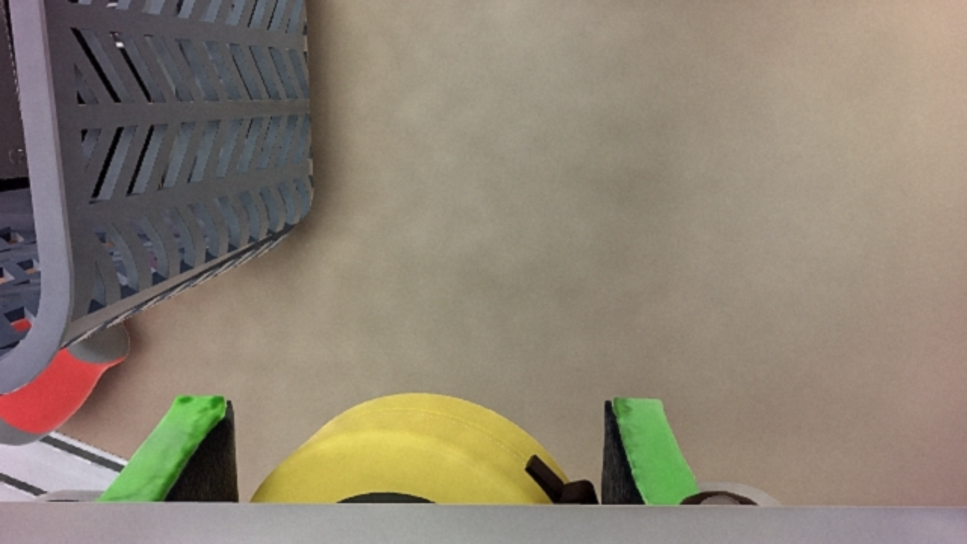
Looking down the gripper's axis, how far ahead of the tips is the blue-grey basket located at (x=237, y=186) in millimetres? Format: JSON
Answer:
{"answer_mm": 78}
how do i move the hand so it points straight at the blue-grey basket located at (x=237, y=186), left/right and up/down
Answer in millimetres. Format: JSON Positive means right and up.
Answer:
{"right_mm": -47, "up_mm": 29}
